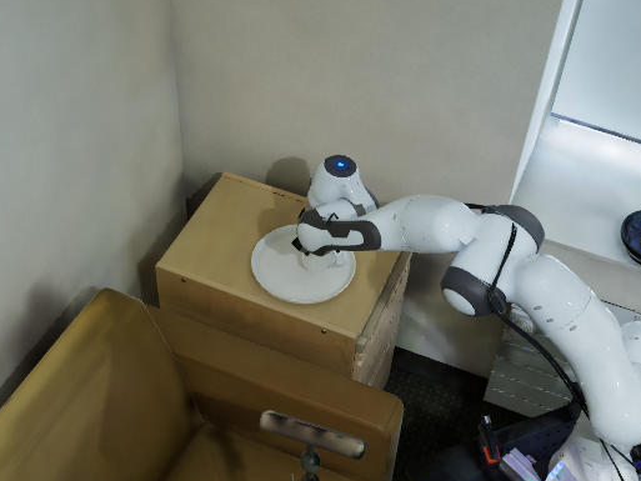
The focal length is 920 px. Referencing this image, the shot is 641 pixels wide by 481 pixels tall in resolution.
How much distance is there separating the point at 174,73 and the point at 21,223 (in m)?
0.69

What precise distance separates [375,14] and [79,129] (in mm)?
739

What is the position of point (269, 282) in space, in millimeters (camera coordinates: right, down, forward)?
(-127, 105, 2282)

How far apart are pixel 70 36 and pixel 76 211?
455mm

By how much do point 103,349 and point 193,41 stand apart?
89.2 cm

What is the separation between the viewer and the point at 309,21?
2.24m

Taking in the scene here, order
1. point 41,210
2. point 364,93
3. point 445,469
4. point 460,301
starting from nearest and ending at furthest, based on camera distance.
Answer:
point 460,301, point 445,469, point 41,210, point 364,93

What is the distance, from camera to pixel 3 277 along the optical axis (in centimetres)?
202.3

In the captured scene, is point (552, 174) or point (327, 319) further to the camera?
point (552, 174)

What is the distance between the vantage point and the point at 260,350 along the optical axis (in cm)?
219.3

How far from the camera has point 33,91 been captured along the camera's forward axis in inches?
75.37

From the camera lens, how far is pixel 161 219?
2737 millimetres

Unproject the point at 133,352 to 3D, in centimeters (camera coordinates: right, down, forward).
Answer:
(-42.0, 25.2, 204.8)

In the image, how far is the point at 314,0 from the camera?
2.19 m

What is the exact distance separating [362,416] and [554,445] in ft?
1.37

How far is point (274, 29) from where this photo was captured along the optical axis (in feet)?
7.52

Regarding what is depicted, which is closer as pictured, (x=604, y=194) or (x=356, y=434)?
(x=356, y=434)

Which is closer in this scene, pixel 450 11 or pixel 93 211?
pixel 450 11

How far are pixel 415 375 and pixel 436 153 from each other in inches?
36.05

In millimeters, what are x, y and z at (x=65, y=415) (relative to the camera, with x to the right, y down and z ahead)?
(-525, 361, 1880)

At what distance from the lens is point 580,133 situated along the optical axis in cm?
269.1

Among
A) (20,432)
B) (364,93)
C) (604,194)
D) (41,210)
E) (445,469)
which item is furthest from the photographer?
(604,194)

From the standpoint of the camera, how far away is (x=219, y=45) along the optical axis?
2.40 m
